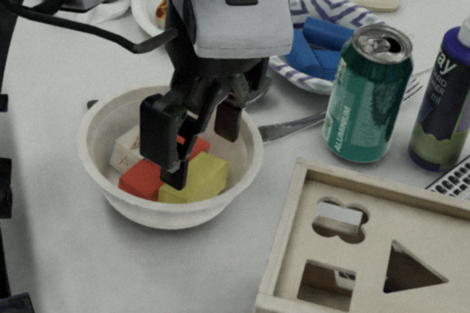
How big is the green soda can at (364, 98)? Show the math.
Physical size: about 12.9 cm
Edge pixels: (346, 159), (387, 25)
Size in the image = sqrt((387 - 346)^2 + (159 - 25)^2) = 140 px
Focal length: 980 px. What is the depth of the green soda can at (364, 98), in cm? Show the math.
Depth = focal length * physical size / size in the image = 980 * 12.9 / 140 = 90.3 cm
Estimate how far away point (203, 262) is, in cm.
80.9
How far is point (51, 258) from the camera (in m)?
0.790
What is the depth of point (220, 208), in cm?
80.7
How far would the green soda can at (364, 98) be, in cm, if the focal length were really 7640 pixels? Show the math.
Depth = focal length * physical size / size in the image = 7640 * 12.9 / 140 = 704.0 cm
